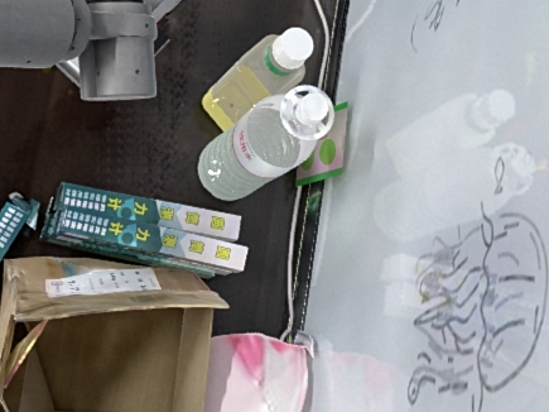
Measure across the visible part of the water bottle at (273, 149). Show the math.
Physical size: about 8.1 cm
Edges: (244, 115), (290, 170)
Size in pixels = sqrt((290 - 244)^2 + (170 - 115)^2) = 72 px
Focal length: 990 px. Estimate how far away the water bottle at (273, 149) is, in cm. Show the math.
Distance from the camera = focal length * physical size / size in pixels = 990 * 8.1 / 72 = 111.4 cm
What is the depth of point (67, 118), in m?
1.253
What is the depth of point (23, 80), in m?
1.241
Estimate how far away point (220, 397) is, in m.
1.157
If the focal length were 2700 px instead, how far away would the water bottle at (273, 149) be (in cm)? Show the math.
Distance from the camera = focal length * physical size / size in pixels = 2700 * 8.1 / 72 = 303.8 cm
